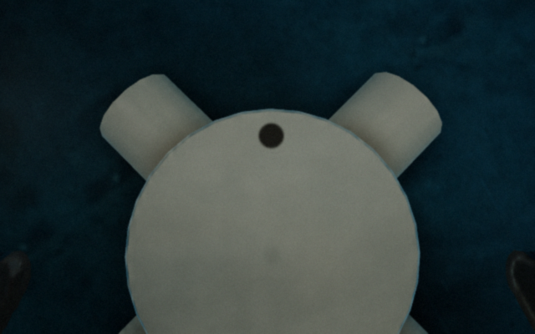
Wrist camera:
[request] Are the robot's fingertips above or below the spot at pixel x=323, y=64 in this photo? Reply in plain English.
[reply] The robot's fingertips appear below the spot at pixel x=323, y=64 in the photo.
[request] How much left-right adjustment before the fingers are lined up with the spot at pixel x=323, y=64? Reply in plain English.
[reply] With respect to the gripper tips, the lateral displacement of the spot at pixel x=323, y=64 is 1.8 centimetres right.
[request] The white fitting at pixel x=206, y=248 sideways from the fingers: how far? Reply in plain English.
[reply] I need to move sideways to line up with the white fitting at pixel x=206, y=248, and the move is 1.4 centimetres left.
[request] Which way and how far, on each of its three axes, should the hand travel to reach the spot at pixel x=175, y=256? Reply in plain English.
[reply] The hand-frame displacement from the fingertips to the spot at pixel x=175, y=256 is 2.1 centimetres left, 1.0 centimetres down and 0.6 centimetres forward.
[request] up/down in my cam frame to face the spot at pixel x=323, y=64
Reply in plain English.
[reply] In the camera picture, the jaws need to travel toward the spot at pixel x=323, y=64 by going up.
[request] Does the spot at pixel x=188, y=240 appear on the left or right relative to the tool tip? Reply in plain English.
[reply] The spot at pixel x=188, y=240 is positioned to the gripper's left.
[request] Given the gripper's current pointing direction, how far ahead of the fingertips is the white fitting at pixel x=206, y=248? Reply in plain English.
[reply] The axial distance from the jaws to the white fitting at pixel x=206, y=248 is 0.7 centimetres.
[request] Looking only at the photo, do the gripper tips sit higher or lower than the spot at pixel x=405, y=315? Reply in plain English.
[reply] The gripper tips are higher in the photo.
